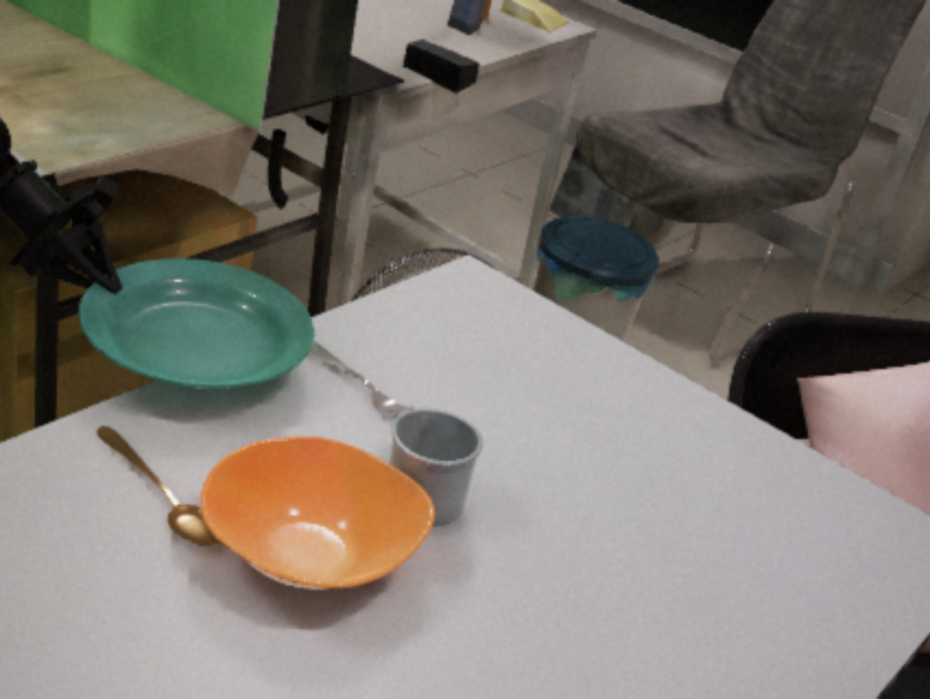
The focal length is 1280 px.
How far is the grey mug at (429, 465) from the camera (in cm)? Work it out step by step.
Actual size ≈ 7.9 cm
Opposite edges: (390, 454), (471, 477)
Apparent size = sqrt((471 - 390)^2 + (477 - 454)^2) = 84 px
Depth = focal length * actual size / apparent size = 1280 * 7.9 / 84 = 120.4 cm
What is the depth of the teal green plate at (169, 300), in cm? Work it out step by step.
Actual size ≈ 24.7 cm
Opposite edges: (78, 313), (314, 334)
Apparent size = sqrt((314 - 78)^2 + (334 - 313)^2) = 237 px
Depth = focal length * actual size / apparent size = 1280 * 24.7 / 237 = 133.4 cm
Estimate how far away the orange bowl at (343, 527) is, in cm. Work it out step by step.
Actual size ≈ 19.9 cm
Opposite edges: (216, 463), (408, 559)
Apparent size = sqrt((408 - 216)^2 + (559 - 463)^2) = 215 px
Depth = focal length * actual size / apparent size = 1280 * 19.9 / 215 = 118.5 cm
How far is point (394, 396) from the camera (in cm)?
141.3
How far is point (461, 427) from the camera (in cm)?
125.6
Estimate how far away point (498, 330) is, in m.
1.573
